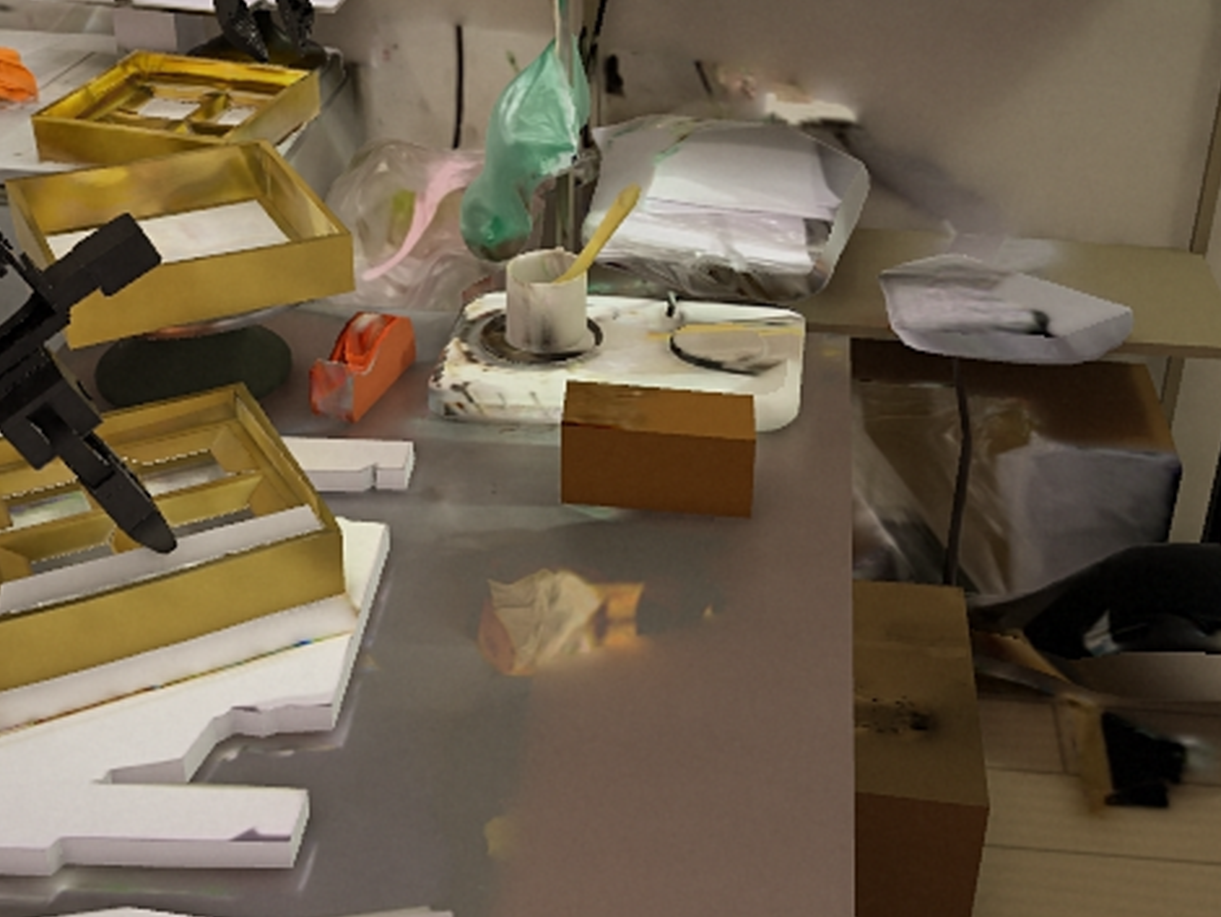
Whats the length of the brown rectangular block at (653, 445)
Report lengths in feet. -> 0.5
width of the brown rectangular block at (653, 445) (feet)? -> 0.4
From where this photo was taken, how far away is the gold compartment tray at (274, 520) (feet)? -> 4.1
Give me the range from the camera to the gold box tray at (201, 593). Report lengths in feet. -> 4.0
